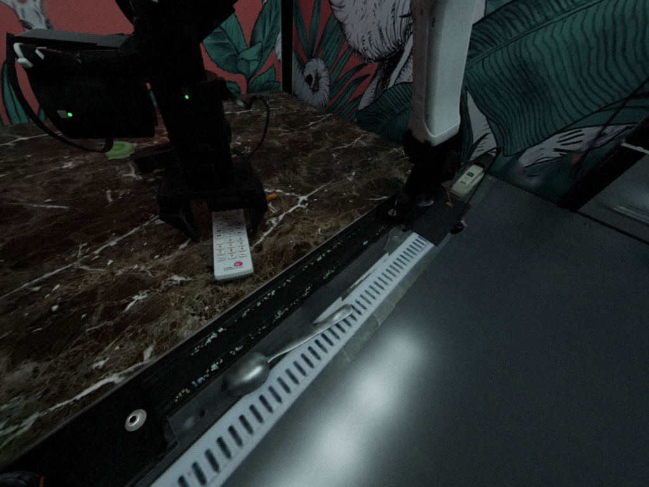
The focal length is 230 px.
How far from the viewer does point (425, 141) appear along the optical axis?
350mm

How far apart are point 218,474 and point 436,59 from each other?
1.519 ft

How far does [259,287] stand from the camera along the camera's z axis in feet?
1.010

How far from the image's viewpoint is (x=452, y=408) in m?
0.235

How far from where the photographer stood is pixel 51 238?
0.320 metres

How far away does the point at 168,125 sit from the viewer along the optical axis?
0.694 feet

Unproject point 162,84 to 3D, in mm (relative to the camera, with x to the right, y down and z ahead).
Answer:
(-132, -130, 185)

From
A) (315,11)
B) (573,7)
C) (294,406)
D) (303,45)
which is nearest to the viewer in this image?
(294,406)

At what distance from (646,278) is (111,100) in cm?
80.2

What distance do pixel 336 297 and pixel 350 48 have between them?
2.658ft

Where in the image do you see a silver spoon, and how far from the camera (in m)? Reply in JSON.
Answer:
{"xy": [256, 368], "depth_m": 0.228}

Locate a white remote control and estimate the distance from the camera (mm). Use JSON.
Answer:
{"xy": [231, 262], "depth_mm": 302}

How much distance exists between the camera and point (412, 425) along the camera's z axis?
22.2 cm

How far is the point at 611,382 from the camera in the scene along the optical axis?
0.898 ft

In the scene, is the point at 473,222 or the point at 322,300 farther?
the point at 473,222

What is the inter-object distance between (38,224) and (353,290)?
1.550 ft

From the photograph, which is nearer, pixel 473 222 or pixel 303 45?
pixel 473 222

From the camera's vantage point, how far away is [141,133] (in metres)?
0.204

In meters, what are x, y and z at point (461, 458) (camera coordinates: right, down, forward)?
(0.127, 0.199, 0.210)
